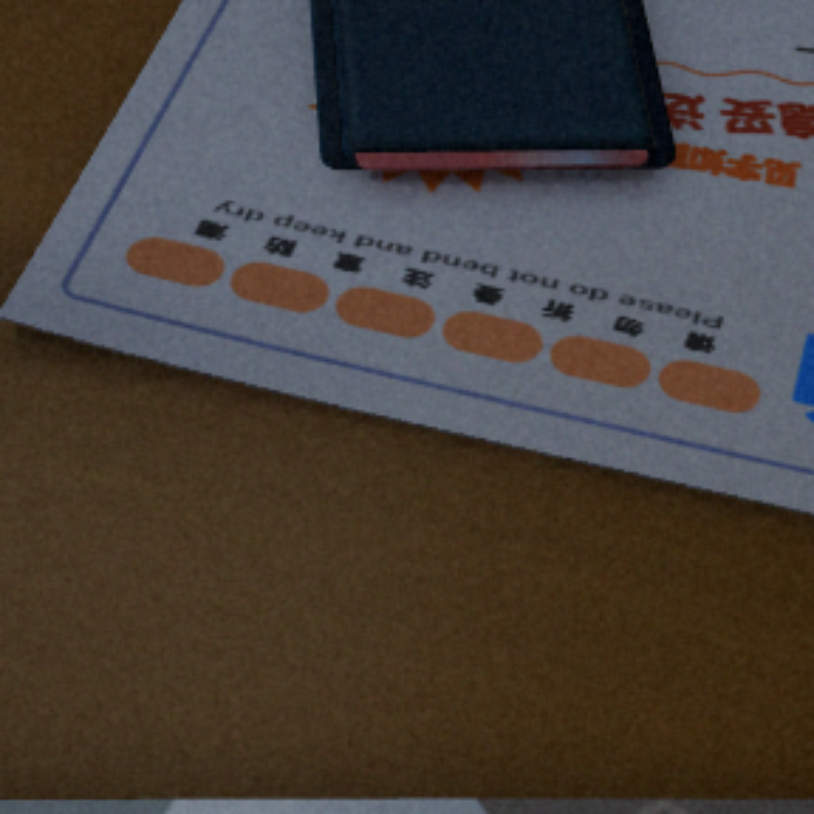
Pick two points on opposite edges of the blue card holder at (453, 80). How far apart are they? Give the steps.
Actual span ≈ 6.4 cm
Opposite edges: (310, 22), (647, 22)
Span in the image = 647 − 310 = 337 px
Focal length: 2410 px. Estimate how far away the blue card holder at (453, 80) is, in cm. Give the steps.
Distance = focal length × actual span / span in the image = 2410 × 6.4 / 337 = 45.8 cm
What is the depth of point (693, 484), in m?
0.384
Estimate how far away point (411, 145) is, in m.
0.428
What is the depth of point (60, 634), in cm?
35.9
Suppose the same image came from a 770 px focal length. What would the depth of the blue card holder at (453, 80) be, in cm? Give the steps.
Distance = focal length × actual span / span in the image = 770 × 6.4 / 337 = 14.6 cm
